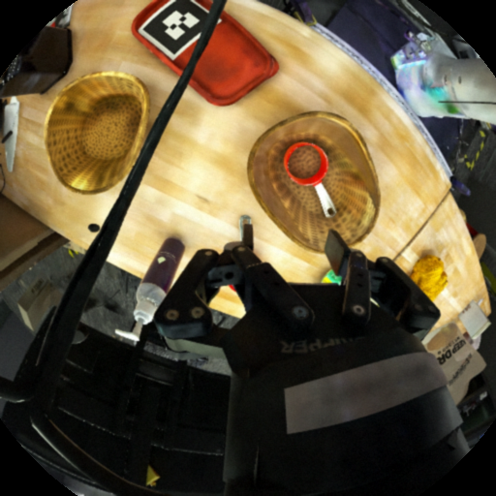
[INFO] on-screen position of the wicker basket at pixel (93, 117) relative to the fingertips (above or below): above
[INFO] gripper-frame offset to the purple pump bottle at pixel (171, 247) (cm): left by 17; down by 10; forward by 15
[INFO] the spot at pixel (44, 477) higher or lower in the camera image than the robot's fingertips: lower
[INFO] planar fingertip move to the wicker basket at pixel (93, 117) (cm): left by 30; up by 15
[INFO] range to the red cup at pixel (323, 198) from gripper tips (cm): 17
